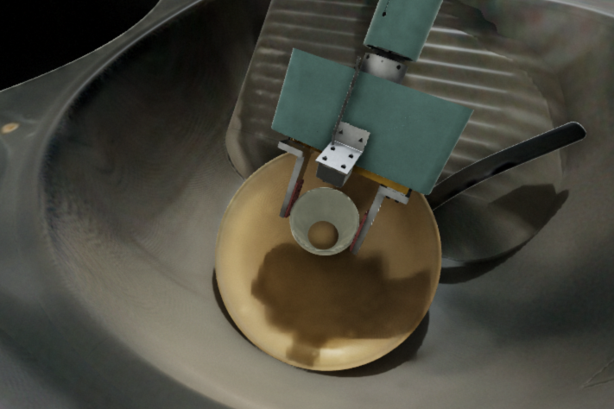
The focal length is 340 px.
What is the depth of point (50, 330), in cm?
16.7
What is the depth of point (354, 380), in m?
0.302
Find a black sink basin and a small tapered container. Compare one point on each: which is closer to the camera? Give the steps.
Black sink basin: pixel (64, 15), depth ≈ 69.3 cm
Small tapered container: pixel (330, 205), depth ≈ 36.6 cm
Depths: 36.6 < 69.3
Answer: small tapered container
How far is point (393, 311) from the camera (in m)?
0.333
